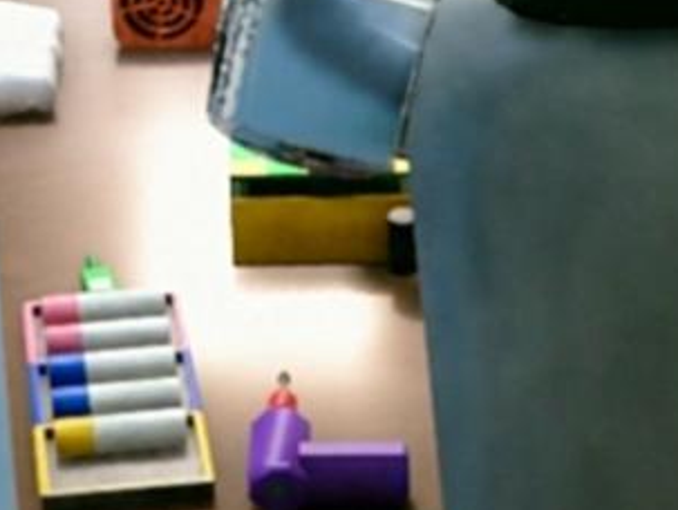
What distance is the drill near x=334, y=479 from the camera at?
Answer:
1.33 m
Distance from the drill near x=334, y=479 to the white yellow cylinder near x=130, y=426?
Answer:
0.11 m
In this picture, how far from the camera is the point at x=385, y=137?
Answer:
1.00 m
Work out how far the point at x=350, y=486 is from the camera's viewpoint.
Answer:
1.33 m
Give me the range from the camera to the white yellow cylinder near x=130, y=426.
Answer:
1.37 m
